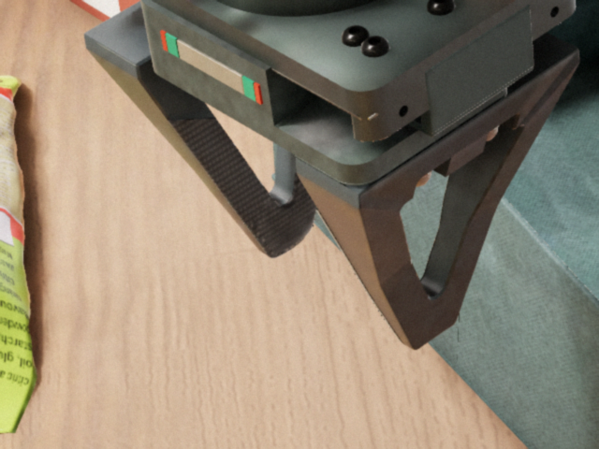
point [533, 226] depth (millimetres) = 779
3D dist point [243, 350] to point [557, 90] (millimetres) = 232
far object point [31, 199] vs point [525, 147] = point [31, 199]
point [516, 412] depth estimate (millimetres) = 701
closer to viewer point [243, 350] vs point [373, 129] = point [373, 129]
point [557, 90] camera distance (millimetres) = 534
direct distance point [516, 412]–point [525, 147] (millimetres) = 173
